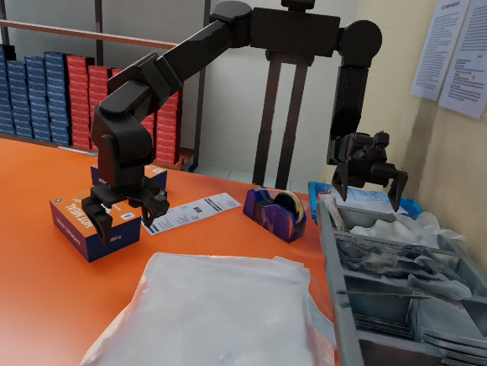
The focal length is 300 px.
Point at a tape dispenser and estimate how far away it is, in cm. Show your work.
Pixel: (264, 209)
Opposite edges: (247, 190), (304, 229)
Apparent size = sqrt((304 - 247)^2 + (229 - 190)^2) = 69 px
Actual size ≈ 17.1 cm
Distance = focal length * actual size / apparent size = 300 * 17.1 / 69 = 74.3 cm
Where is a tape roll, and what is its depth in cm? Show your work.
Pixel: (289, 200)
Opposite edges: (277, 193), (303, 215)
Apparent size = sqrt((303 - 277)^2 + (215 - 193)^2) = 34 px
Actual size ≈ 7.9 cm
Distance = focal length * actual size / apparent size = 300 * 7.9 / 34 = 69.7 cm
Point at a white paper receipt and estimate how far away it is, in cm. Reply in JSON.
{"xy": [175, 219], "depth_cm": 74.1}
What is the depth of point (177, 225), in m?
0.719
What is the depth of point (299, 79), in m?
1.074
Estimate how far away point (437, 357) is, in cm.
38.2
